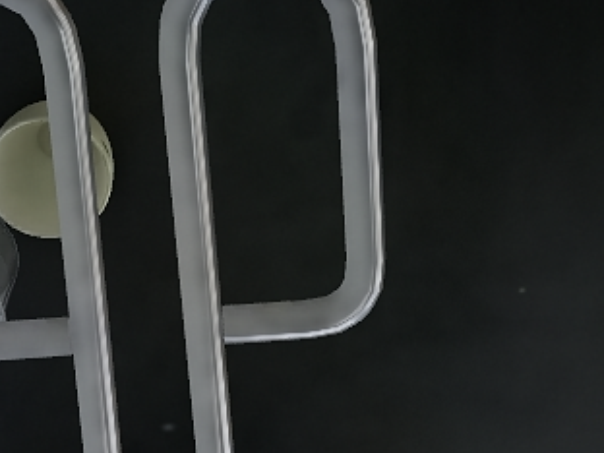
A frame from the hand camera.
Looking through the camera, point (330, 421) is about 52.8 centimeters away.
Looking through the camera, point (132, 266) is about 49.7 centimeters away.
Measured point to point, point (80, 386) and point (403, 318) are 32.0 centimeters apart.
